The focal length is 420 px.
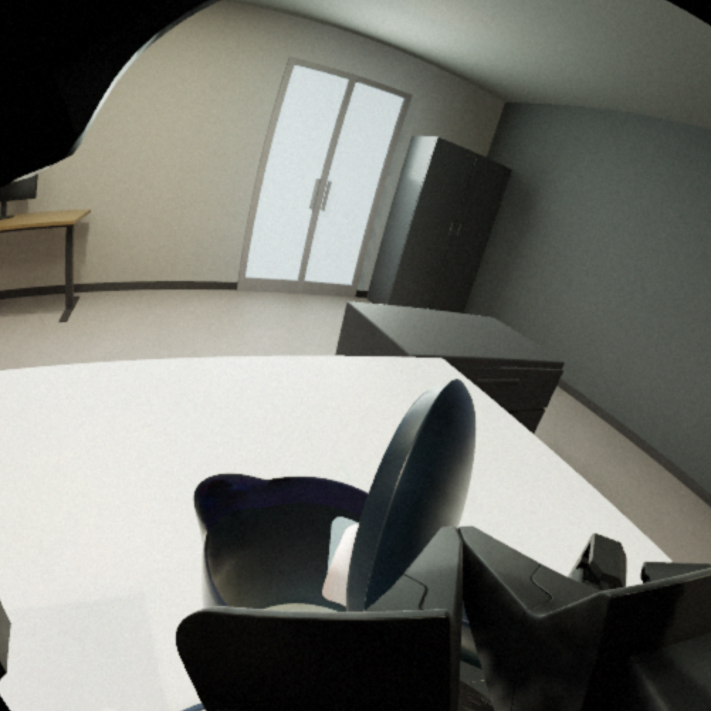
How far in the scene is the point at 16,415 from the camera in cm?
53.5

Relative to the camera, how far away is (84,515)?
40.7cm

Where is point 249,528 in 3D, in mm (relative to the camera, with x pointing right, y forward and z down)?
(-72, 248, 109)

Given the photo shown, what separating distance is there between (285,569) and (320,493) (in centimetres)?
9.4

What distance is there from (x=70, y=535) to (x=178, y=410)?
0.970 ft

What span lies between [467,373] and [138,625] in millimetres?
1249

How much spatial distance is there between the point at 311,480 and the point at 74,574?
327mm

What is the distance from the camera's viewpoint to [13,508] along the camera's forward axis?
37.9cm

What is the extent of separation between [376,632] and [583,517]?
2.354ft

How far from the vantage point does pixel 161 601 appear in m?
0.337

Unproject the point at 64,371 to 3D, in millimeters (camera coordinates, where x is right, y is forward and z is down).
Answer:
(-571, 683, 3)

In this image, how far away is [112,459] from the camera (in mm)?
509

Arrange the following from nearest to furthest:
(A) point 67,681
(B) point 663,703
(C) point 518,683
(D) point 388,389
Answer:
(B) point 663,703, (C) point 518,683, (A) point 67,681, (D) point 388,389

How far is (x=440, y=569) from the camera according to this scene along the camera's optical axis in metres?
0.068

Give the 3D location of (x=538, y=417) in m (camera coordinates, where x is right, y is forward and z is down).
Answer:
(0.818, 1.718, 0.265)

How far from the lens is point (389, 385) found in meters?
0.893

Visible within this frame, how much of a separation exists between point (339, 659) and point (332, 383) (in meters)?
0.815

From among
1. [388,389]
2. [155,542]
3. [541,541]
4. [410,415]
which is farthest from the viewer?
[388,389]

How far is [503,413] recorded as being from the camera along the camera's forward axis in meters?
0.887

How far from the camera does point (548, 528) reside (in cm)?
54.8

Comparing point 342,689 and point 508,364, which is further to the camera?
point 508,364

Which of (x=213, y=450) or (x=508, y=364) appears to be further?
(x=508, y=364)

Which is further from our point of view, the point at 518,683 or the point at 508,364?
the point at 508,364
